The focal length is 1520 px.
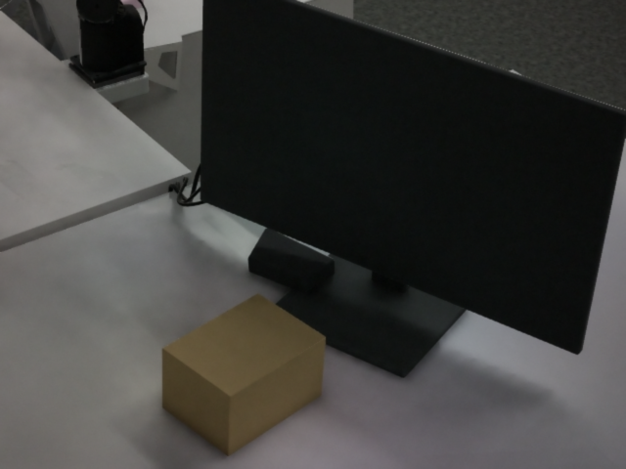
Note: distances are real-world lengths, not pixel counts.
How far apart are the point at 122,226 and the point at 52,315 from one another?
20.6cm

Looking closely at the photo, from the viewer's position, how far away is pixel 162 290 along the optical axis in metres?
1.911

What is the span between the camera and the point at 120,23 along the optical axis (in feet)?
7.490

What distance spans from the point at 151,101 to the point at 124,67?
33.5 cm

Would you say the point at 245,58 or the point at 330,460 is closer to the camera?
the point at 330,460

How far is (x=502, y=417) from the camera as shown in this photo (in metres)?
1.751

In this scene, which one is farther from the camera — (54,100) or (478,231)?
(54,100)

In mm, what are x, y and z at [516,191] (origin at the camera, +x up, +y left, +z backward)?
(49, -228, -1701)

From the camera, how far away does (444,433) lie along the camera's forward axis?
67.88 inches

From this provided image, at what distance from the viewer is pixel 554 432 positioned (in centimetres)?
173.5

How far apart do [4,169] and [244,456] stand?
65.1 cm

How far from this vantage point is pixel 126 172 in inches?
83.41

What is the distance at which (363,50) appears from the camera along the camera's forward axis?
1.722 m

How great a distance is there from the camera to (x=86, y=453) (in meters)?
1.666

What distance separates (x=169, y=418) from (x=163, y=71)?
3.290ft

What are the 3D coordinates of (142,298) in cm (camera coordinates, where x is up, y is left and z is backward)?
(-8.0, 21.3, -189.6)

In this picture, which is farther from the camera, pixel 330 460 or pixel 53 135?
pixel 53 135
